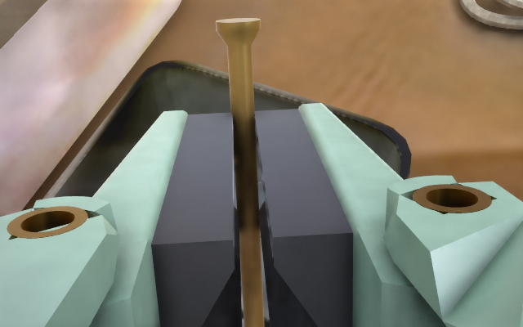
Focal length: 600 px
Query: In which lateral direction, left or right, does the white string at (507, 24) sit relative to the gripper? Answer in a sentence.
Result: To reach the white string at (507, 24), the hand has to go right.
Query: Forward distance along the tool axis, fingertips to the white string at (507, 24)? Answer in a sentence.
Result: The remaining forward travel before the fingers are even with the white string at (507, 24) is 141 mm.
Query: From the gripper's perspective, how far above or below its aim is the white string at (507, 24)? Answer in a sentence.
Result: According to the wrist camera, the white string at (507, 24) sits relative to the claw's center line at 11 mm up.
